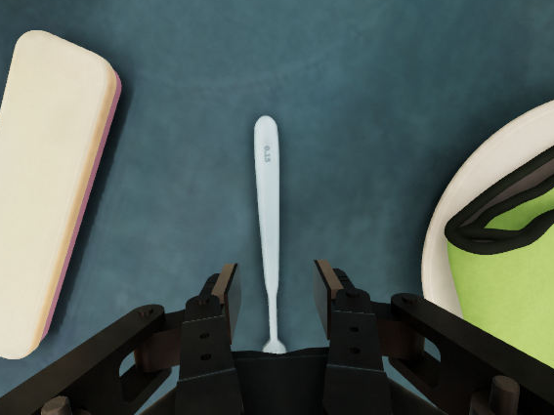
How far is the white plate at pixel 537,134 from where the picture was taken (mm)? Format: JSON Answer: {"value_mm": 184}
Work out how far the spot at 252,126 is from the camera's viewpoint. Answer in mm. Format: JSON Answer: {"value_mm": 194}
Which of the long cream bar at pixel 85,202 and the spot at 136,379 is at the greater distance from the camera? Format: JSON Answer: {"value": "long cream bar at pixel 85,202"}
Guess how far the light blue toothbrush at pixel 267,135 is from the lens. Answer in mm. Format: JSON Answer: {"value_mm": 188}
